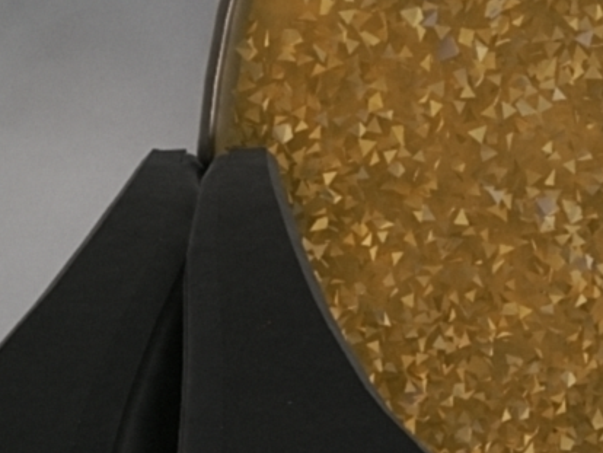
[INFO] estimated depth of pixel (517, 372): 5 inches
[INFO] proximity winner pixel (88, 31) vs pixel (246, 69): Pixel (246, 69)
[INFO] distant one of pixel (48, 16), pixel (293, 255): Pixel (48, 16)
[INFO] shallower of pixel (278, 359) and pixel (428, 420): Pixel (278, 359)
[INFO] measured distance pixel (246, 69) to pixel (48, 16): 4 inches
